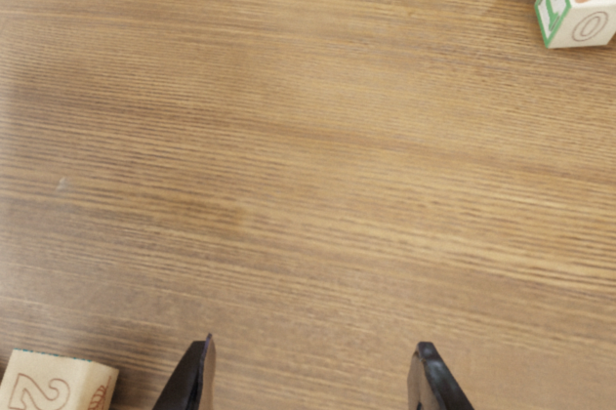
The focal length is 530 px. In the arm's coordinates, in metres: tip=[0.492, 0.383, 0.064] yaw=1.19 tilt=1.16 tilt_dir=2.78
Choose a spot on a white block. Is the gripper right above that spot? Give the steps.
White block: at (581, 5)
Spot straight below the gripper: (316, 391)
Gap right in the picture ≈ 0.123 m
Gap up in the picture ≈ 0.167 m
Picture right, in the arm's axes = (cos(yaw), sin(yaw)) = (cos(1.19), sin(1.19)) = (0.372, 0.928)
Picture up, in the arm's axes = (-sin(yaw), cos(yaw)) = (-0.928, 0.372)
Move = gap right * picture right + gap up * picture up = 0.123 * (0.372, 0.928) + 0.167 * (-0.928, 0.372) = (-0.109, 0.176) m
New position = tip + move = (0.492, 0.383) + (-0.109, 0.176) = (0.383, 0.559) m
Length of the move = sqrt((-0.109)^2 + 0.176^2) = 0.207 m
Lined up (within 0.02 m)? 0.207 >= 0.02, so no
